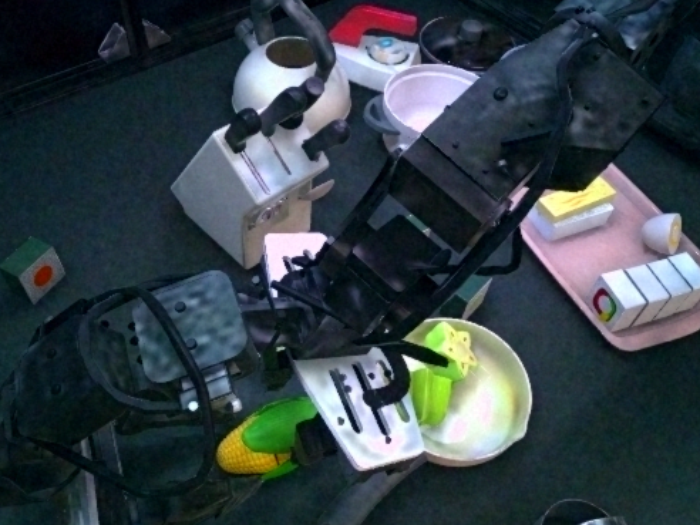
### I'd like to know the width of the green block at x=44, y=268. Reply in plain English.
Roughly 1.8 inches.

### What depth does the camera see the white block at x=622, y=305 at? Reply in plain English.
Roughly 20.2 inches from the viewpoint.

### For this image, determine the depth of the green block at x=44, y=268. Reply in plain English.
About 19.8 inches.

